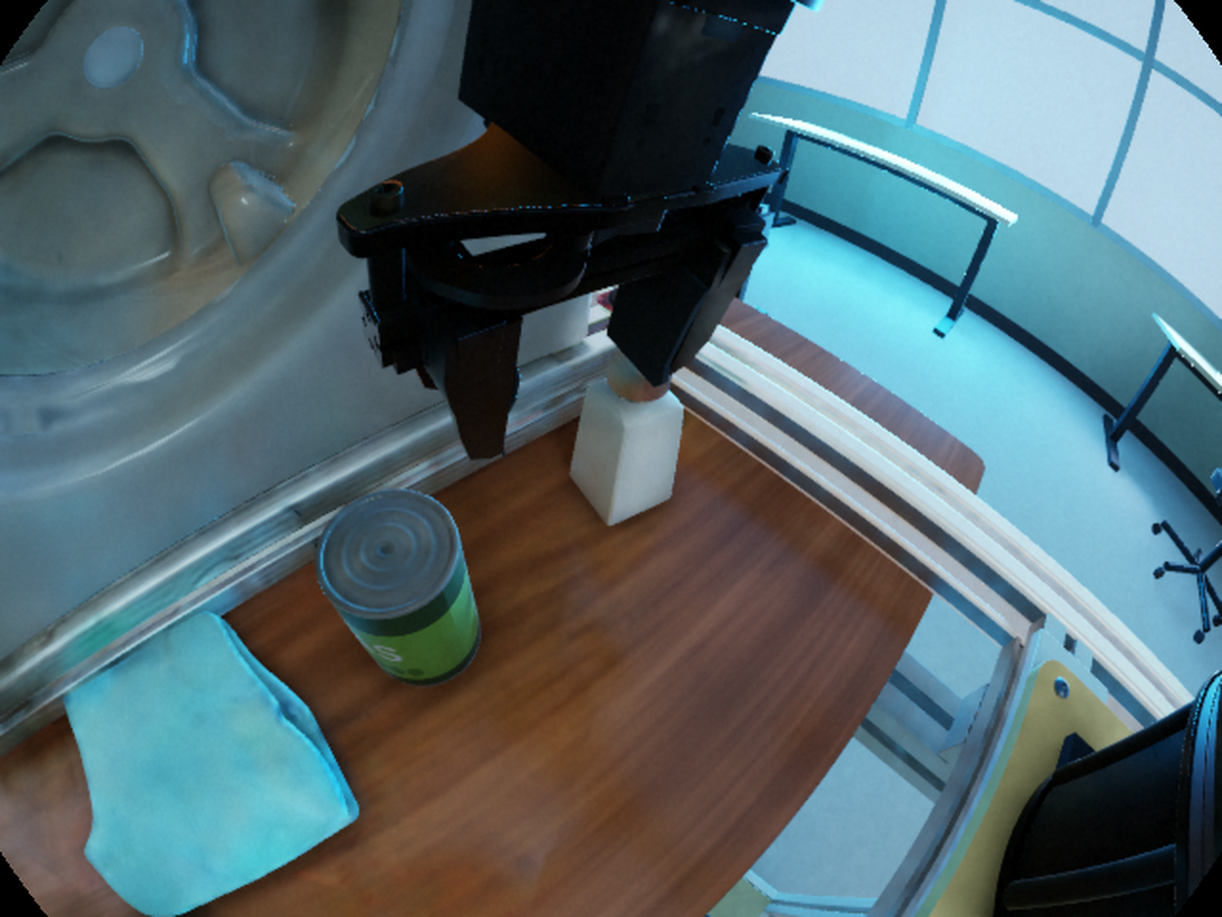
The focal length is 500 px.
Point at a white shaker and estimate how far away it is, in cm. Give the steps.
Pixel: (623, 486)
Endpoints: (578, 430), (677, 447)
Apparent span = sqrt((677 - 578)**2 + (447 - 430)**2) = 100 px
True span ~ 4.2 cm
Distance = focal length * true span / apparent span = 500 * 4.2 / 100 = 21.0 cm
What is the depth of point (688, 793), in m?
0.143
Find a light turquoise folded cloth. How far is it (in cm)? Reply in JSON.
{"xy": [176, 774], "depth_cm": 10.4}
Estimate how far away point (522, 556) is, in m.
0.205
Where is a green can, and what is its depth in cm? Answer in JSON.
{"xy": [390, 566], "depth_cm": 12.9}
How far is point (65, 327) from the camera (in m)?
0.115
